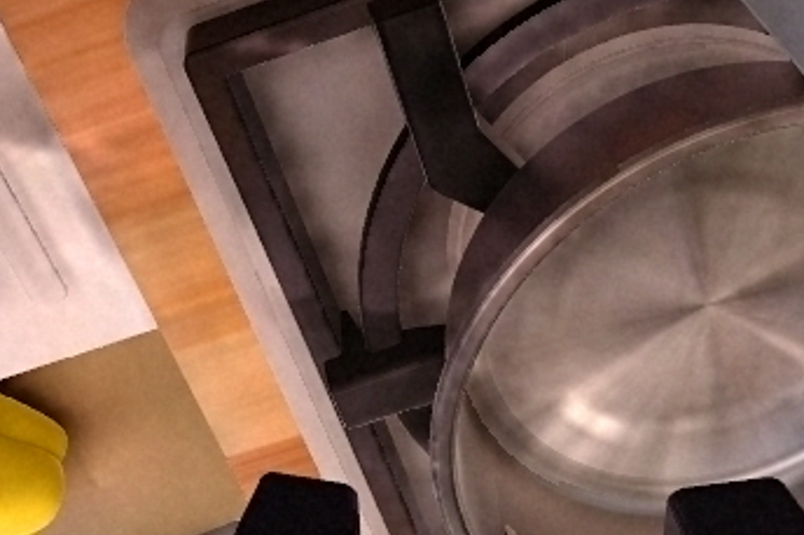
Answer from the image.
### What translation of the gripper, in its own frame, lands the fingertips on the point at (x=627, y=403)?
2.9 cm to the right, then 2.4 cm down, then 5.1 cm forward

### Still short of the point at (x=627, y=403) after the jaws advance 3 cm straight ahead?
yes

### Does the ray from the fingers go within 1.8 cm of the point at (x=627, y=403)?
no

